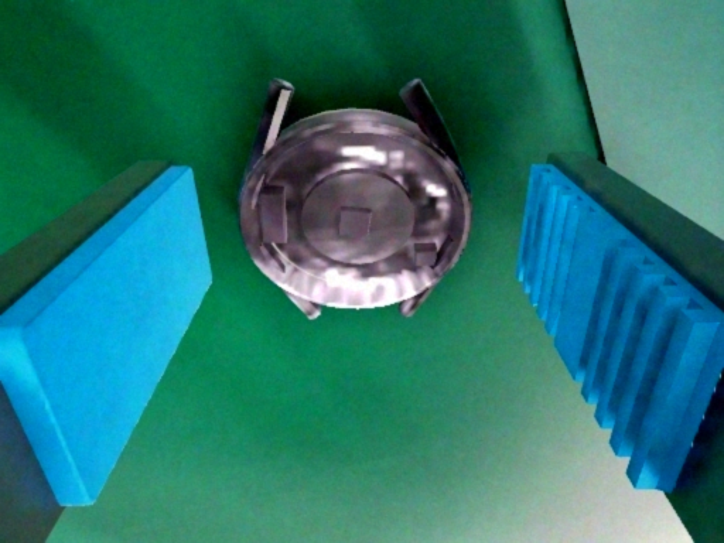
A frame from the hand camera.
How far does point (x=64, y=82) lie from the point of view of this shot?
8.2cm.
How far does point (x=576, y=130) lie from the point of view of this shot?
8.9cm.
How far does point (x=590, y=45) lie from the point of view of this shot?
7.5cm.
